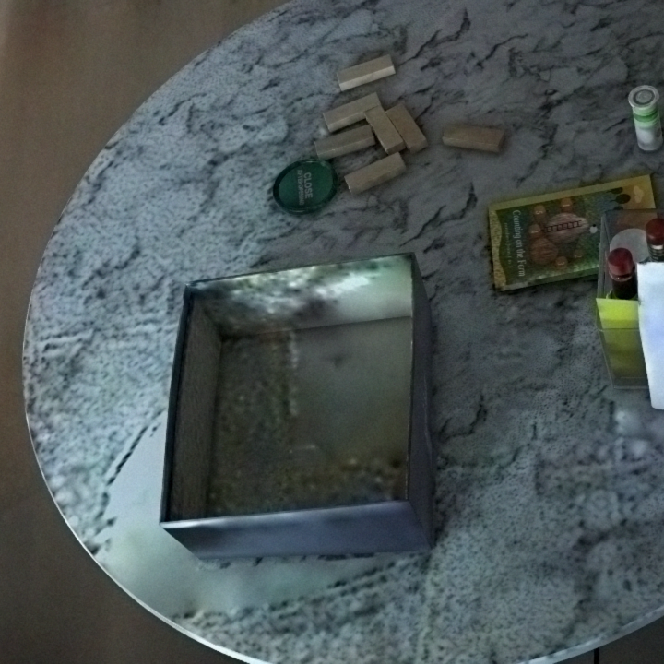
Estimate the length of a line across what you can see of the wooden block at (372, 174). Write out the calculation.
True size ≈ 7.6 cm
Endpoints: (347, 186), (403, 161)
Size in pixels = √((403 − 347)² + (186 − 161)²) = 61 px
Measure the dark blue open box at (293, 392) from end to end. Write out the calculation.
True size ≈ 32.9 cm
Endpoints: (290, 267), (299, 555)
Size in pixels = √((299 − 290)² + (555 − 267)²) = 288 px
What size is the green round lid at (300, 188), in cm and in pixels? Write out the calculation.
True size ≈ 8.6 cm
Endpoints: (274, 201), (335, 171)
Size in pixels = √((335 − 274)² + (201 − 171)²) = 68 px
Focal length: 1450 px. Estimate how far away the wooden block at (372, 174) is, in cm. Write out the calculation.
Distance from the camera = focal length × true size ÷ size in pixels = 1450 × 7.6 ÷ 61 = 180.7 cm
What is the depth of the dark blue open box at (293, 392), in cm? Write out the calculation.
Distance from the camera = focal length × true size ÷ size in pixels = 1450 × 32.9 ÷ 288 = 165.6 cm
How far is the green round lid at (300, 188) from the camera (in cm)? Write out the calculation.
Distance from the camera = focal length × true size ÷ size in pixels = 1450 × 8.6 ÷ 68 = 183.4 cm
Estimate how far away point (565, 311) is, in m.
1.638
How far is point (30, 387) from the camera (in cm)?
182.0
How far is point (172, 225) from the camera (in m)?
1.894
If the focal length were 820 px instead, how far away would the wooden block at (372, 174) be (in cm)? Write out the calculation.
Distance from the camera = focal length × true size ÷ size in pixels = 820 × 7.6 ÷ 61 = 102.2 cm
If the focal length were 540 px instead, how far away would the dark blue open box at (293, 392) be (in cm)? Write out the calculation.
Distance from the camera = focal length × true size ÷ size in pixels = 540 × 32.9 ÷ 288 = 61.7 cm
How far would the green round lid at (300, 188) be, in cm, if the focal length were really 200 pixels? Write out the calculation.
Distance from the camera = focal length × true size ÷ size in pixels = 200 × 8.6 ÷ 68 = 25.3 cm
